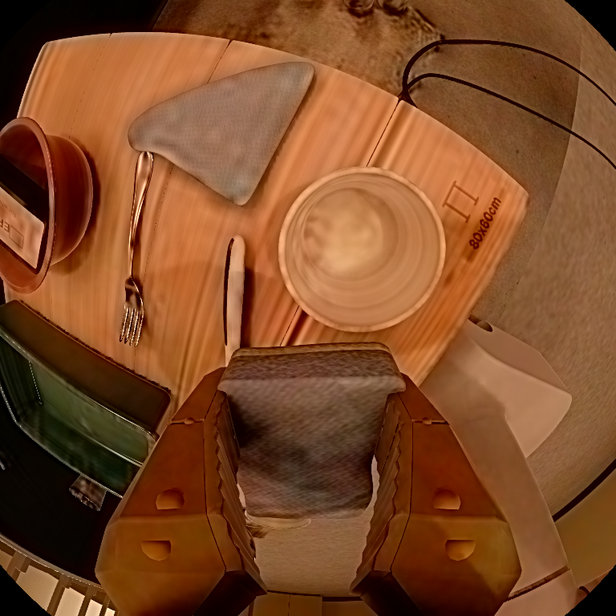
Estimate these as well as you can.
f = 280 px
Lateral offset direction of the cream round container at pixel column 332, row 262 relative to the TCP: left or right? Answer in a sentence.
In this image, the cream round container at pixel column 332, row 262 sits on the gripper's right.
Test item: indicate whether the silver fork at pixel column 144, row 173 is located left or right of the gripper. Answer in a sentence.
Aligning the TCP with the silver fork at pixel column 144, row 173 requires a shift to the left.
Where is the grey cloth at pixel column 208, row 124 relative to my fingertips, in my own frame? Report lengths in inches. Answer in a sentence.
The end effector reaches the grey cloth at pixel column 208, row 124 with its fingertips after moving 3 inches to the left, 6 inches up and 5 inches forward.
How much does the wrist need to advance for the fingertips to be even with the silver fork at pixel column 144, row 173? Report lengths in inches. Answer in a sentence.
The fingertips would come level with the silver fork at pixel column 144, row 173 after a forward move of 5 inches.
Please tell me the depth of the cream round container at pixel column 332, row 262 as seen from the camera. Report lengths in inches. Answer in a sentence.
From the viewpoint of this photo, the cream round container at pixel column 332, row 262 is 9 inches away.
